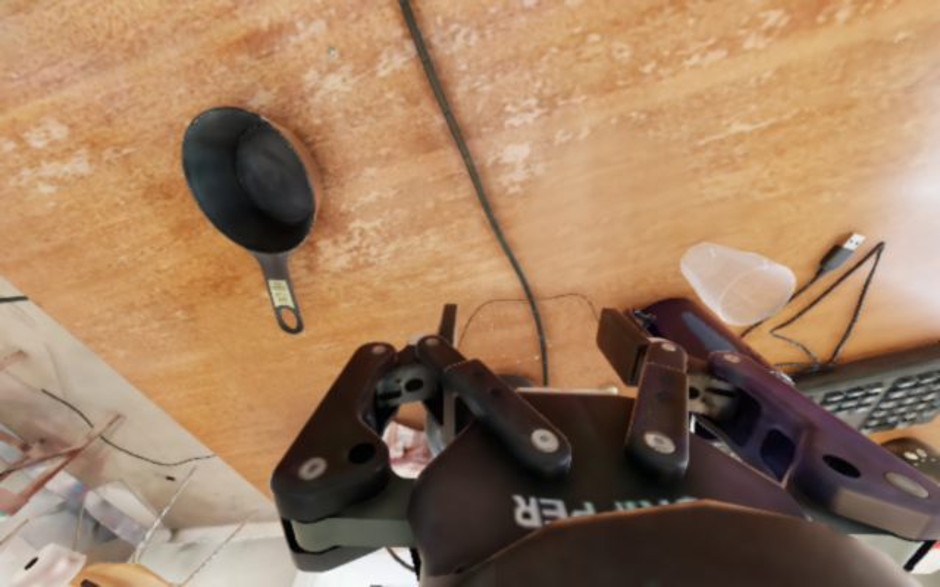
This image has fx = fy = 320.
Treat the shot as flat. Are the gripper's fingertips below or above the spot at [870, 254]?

Below

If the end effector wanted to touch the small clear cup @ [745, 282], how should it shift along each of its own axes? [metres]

Right: 0.191 metres / down: 0.011 metres / forward: 0.087 metres

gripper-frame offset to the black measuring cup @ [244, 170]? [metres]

Left: 0.200 metres / up: 0.072 metres / forward: 0.097 metres

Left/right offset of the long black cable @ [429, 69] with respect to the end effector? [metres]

Left: 0.056 metres

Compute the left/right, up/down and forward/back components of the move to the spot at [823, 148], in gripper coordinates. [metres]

Right: 0.231 metres / up: 0.088 metres / forward: 0.105 metres

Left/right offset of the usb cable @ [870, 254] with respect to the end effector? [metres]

Right: 0.318 metres

